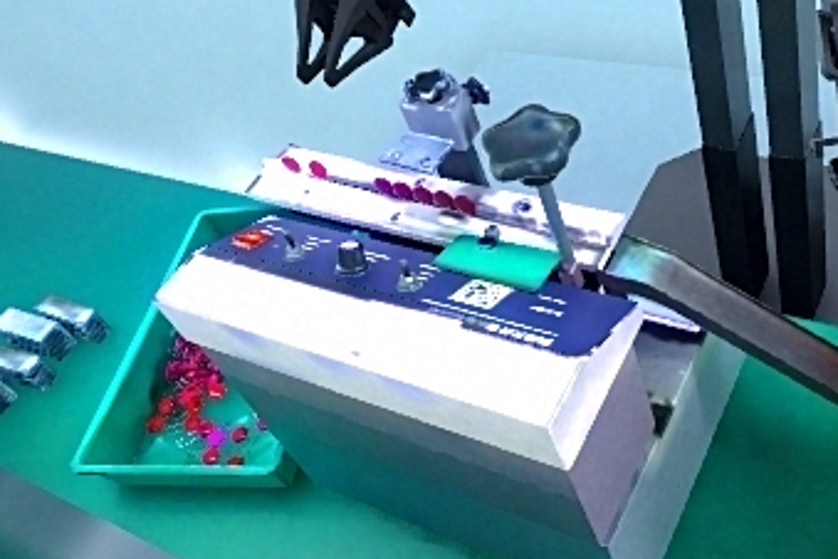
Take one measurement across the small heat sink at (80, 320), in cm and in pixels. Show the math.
True span ≈ 9.8 cm
Edges: (40, 300), (108, 334)
Span in pixels = √((108 - 40)² + (334 - 300)²) = 76 px
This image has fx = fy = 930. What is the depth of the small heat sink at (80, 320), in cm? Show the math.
Depth = focal length · true span / span in pixels = 930 · 9.8 / 76 = 119.9 cm
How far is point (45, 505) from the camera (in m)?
0.603
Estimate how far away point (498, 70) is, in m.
2.572
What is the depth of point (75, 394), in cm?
110.4
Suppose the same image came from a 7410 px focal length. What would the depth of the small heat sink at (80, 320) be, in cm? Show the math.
Depth = focal length · true span / span in pixels = 7410 · 9.8 / 76 = 955.5 cm
